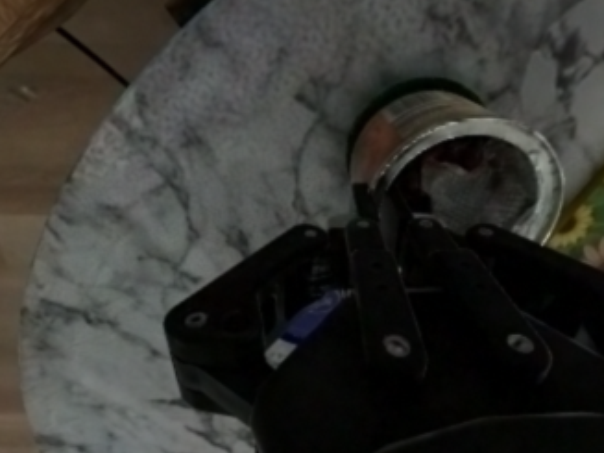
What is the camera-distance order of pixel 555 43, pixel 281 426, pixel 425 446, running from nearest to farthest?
pixel 425 446 < pixel 281 426 < pixel 555 43

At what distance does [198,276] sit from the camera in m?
0.271

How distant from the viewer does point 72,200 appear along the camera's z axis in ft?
0.795

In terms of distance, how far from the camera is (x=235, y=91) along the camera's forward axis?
0.682 ft

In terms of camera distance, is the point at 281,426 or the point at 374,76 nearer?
the point at 281,426

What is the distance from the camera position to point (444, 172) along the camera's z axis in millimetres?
186

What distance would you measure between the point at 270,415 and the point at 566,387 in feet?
0.190

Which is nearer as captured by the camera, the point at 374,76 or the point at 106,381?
the point at 374,76

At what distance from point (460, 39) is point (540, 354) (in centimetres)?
17.9

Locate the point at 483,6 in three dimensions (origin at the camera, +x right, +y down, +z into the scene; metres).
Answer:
(0.093, -0.114, 0.185)

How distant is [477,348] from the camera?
7.9cm

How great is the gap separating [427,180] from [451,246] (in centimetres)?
8.2

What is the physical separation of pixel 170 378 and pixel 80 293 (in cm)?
10.5

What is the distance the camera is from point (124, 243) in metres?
0.258

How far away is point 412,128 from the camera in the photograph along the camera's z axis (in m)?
0.151

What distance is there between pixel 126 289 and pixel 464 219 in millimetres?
235

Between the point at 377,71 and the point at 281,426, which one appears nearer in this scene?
the point at 281,426

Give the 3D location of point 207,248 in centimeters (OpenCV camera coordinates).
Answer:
(-6.5, 1.5, 25.9)

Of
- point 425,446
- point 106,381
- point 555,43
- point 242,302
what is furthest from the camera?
point 106,381

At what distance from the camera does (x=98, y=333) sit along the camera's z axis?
0.299 m

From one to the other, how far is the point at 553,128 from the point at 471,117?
11.9cm

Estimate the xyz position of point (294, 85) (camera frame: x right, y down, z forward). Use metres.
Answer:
(-0.004, -0.079, 0.206)

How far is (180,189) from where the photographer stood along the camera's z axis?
0.780ft
